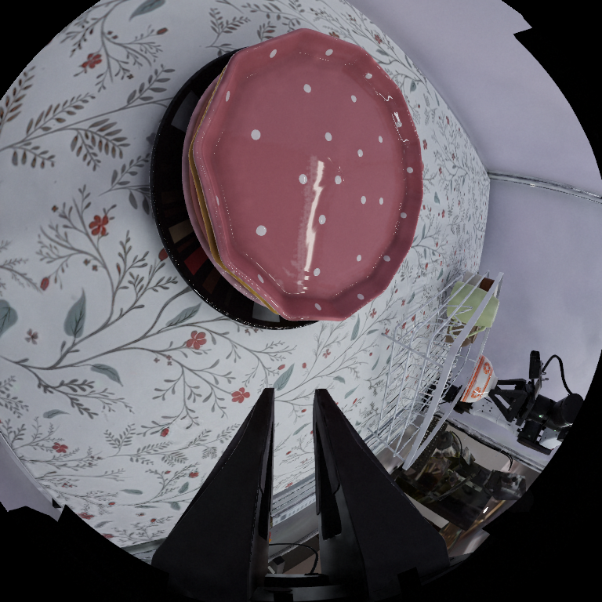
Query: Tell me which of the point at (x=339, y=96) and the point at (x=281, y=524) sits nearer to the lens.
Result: point at (x=339, y=96)
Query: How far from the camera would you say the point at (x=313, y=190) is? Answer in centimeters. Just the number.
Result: 13.9
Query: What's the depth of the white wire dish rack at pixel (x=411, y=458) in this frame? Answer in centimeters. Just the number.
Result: 34.5
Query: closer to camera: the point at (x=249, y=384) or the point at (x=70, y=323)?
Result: point at (x=70, y=323)
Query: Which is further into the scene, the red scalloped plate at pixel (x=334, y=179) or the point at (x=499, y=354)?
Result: point at (x=499, y=354)
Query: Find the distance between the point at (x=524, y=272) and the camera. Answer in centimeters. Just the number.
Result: 63.9
